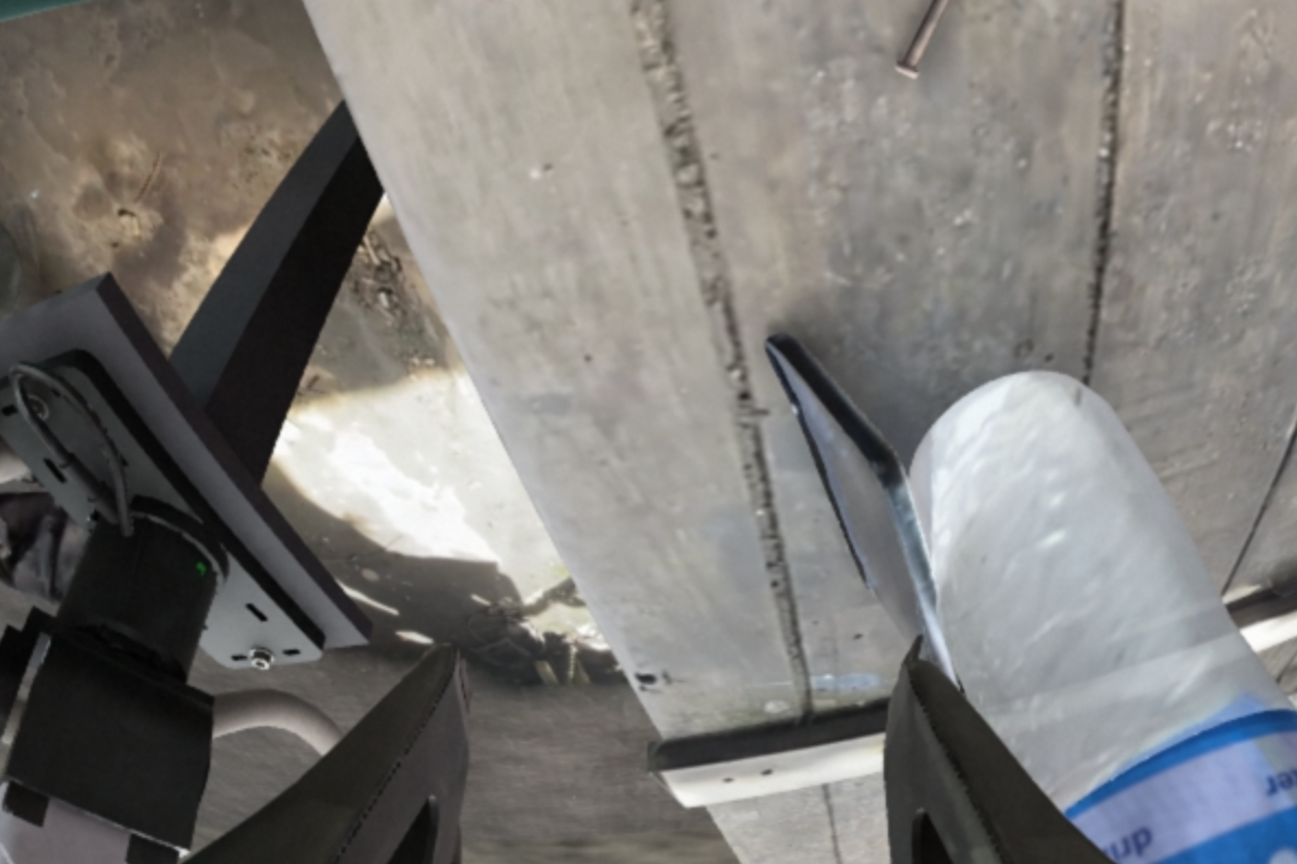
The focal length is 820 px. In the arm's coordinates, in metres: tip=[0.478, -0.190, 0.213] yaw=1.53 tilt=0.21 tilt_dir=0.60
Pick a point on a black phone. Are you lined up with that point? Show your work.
Black phone: at (834, 418)
Where the gripper would land: (636, 140)
Offset right in the picture ≈ 0.057 m
Offset up in the picture ≈ -0.064 m
Picture right, in the arm's axes = (cos(yaw), sin(yaw)) = (cos(1.53), sin(1.53)) = (0.041, 0.999)
Picture up, in the arm's axes = (-sin(yaw), cos(yaw)) = (-0.999, 0.041)
Move = offset right × picture right + offset up × picture up = 0.057 × (0.041, 0.999) + (-0.064) × (-0.999, 0.041) = (0.066, 0.054) m
New position = tip + move = (0.478, -0.190) + (0.066, 0.054) = (0.544, -0.136) m
Distance to move = √(0.066² + 0.054²) = 0.085 m
Lined up (within 0.02 m)? 0.085 ≥ 0.02, so no
